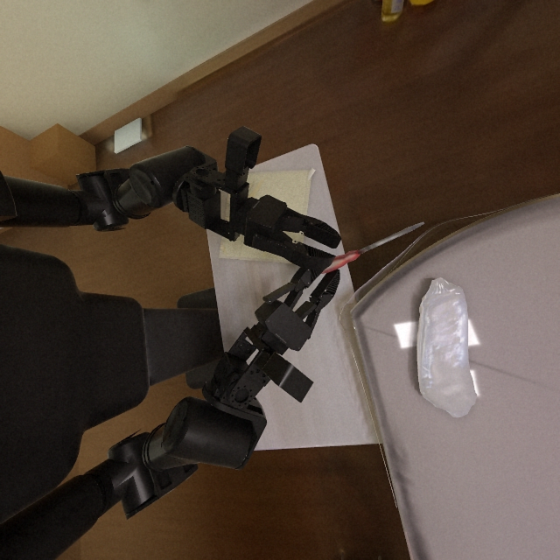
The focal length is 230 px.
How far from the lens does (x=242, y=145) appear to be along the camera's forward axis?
288mm

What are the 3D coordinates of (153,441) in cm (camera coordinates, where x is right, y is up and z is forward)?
(-23.1, -29.5, 42.2)

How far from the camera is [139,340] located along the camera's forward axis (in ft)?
1.59

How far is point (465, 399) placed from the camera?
37.7 centimetres

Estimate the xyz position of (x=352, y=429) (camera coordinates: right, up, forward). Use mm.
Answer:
(168, -347, 538)

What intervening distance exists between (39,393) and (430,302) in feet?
1.93

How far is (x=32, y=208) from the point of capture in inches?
15.46

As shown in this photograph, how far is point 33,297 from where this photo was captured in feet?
1.01

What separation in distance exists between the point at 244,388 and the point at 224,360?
7.5cm

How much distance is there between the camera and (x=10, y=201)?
327 mm

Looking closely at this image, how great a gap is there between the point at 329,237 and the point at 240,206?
0.16 metres

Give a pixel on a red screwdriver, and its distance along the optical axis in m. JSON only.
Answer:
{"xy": [348, 258], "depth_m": 0.370}

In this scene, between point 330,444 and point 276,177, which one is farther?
point 276,177

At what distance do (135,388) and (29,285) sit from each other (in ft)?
0.83

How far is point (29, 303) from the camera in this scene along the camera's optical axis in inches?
11.92

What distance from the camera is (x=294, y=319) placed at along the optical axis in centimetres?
35.8

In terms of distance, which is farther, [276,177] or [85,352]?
[276,177]

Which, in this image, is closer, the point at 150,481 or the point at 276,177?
the point at 150,481
